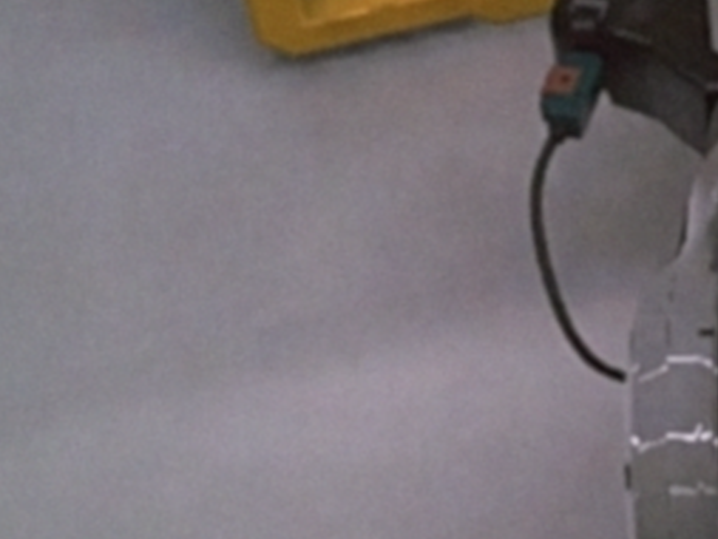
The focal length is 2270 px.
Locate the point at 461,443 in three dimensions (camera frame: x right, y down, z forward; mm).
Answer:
(30, 50, 659)

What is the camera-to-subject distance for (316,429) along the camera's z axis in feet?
2.20

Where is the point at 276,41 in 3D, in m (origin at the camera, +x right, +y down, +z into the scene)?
(-0.027, -0.074, 0.741)

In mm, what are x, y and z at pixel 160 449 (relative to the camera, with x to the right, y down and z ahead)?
(-57, 52, 675)

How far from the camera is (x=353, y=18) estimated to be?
738mm

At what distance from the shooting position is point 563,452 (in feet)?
2.14

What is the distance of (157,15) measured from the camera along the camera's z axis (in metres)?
0.78

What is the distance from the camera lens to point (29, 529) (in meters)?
0.67

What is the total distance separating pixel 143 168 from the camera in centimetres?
74.2

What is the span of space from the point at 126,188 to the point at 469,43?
4.78 inches

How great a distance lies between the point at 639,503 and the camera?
17.25 inches

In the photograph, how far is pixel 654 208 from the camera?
27.49 inches

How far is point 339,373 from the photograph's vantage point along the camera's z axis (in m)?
0.68
